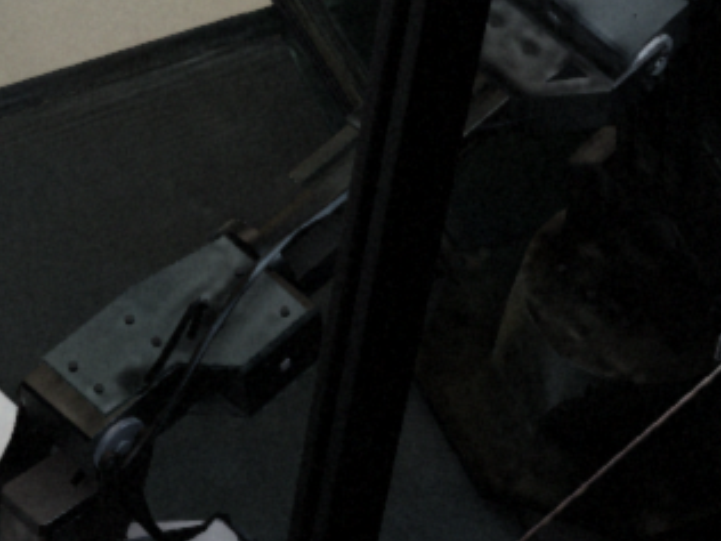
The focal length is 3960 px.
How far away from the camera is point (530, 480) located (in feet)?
6.820

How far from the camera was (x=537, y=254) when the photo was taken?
6.812ft

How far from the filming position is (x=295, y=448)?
6.910 feet

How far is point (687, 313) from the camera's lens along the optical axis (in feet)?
6.628

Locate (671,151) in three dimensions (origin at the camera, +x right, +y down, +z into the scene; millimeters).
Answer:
(150, -57, 1920)

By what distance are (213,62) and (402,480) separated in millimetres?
298

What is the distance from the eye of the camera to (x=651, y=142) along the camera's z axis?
1926 mm

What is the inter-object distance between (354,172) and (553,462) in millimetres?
1051

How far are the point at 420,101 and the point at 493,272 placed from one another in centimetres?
115.8

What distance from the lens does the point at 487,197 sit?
2.225 metres

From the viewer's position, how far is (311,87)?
225.9cm

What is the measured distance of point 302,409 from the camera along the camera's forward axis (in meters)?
2.122

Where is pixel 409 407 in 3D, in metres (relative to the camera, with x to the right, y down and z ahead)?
(0.026, 0.074, 2.131)

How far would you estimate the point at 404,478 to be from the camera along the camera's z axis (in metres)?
2.103

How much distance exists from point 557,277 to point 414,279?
3.287 feet

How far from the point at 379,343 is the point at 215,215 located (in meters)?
1.111

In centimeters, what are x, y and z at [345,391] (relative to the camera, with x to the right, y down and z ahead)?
(-0.4, 3.4, 110.7)

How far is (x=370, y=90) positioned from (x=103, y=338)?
635 mm
